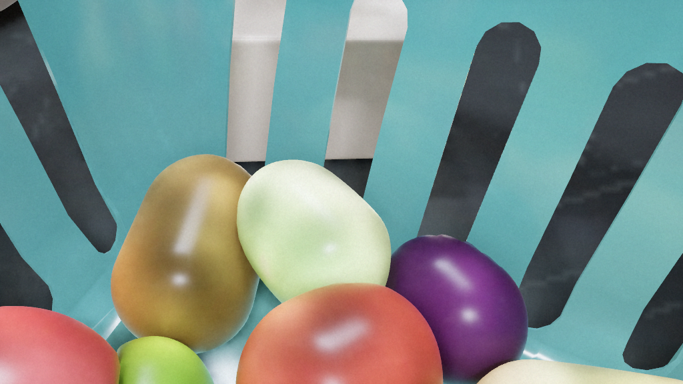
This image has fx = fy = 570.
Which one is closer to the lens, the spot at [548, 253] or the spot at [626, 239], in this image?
The spot at [626, 239]

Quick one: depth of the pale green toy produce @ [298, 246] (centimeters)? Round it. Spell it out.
Thirteen centimetres

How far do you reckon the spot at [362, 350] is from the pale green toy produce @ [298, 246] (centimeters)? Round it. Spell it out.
Three centimetres

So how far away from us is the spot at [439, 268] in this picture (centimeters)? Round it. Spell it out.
Fourteen centimetres

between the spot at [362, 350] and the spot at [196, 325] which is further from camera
The spot at [196, 325]

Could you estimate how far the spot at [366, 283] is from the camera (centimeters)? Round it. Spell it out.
Thirteen centimetres

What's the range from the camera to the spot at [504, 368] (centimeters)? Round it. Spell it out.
Thirteen centimetres

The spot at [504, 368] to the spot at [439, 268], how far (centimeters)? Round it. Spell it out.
Three centimetres

